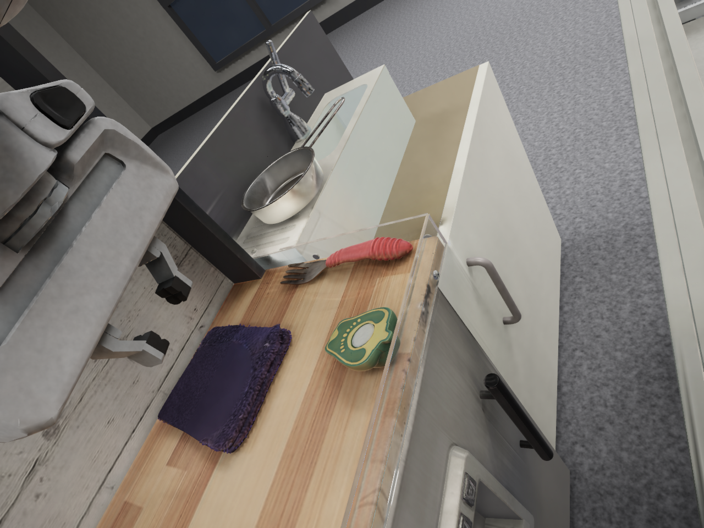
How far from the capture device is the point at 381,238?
0.347m

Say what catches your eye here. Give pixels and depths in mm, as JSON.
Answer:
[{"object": "purple folded cloth", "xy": [248, 359], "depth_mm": 350}, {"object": "fork", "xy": [374, 249], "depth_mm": 342}, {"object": "green toy", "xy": [352, 350], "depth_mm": 276}, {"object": "silver metal vessel", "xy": [282, 187], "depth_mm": 516}]

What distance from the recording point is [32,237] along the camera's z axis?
22.4cm

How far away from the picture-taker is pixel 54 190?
0.237 m

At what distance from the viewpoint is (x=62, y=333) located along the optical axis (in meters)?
0.228

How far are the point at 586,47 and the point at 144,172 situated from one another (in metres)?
1.463

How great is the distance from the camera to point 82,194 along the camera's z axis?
10.45 inches

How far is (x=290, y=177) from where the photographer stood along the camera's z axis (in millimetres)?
516

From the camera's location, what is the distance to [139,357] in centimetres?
28.1

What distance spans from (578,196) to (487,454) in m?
0.754

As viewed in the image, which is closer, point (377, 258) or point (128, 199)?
point (128, 199)

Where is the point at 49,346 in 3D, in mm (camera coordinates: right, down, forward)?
(-152, 41, 220)

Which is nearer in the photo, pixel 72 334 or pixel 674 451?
pixel 72 334

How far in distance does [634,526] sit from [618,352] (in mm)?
253

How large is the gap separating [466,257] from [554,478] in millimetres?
312

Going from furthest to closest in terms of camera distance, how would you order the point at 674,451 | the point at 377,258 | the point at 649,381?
the point at 649,381 > the point at 674,451 > the point at 377,258

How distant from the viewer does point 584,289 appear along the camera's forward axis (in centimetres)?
81.3

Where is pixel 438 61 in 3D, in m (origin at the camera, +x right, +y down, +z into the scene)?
(0.373, -0.875, 1.894)
